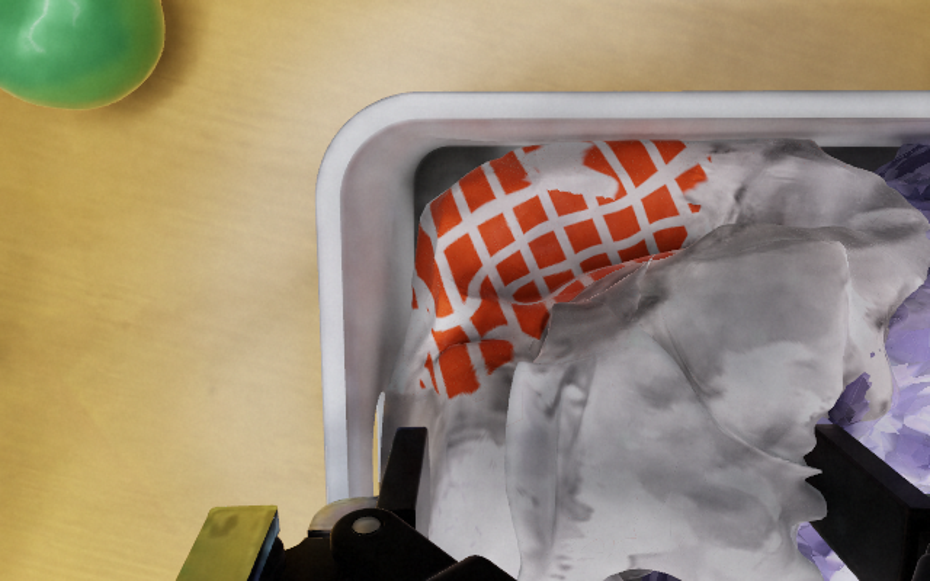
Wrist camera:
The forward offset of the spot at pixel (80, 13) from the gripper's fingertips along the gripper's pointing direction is 11 centimeters.
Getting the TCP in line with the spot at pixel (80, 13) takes 18 centimeters to the left and 12 centimeters up.
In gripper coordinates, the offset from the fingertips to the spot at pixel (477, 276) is 3 centimeters to the left, 3 centimeters up and 6 centimeters forward.
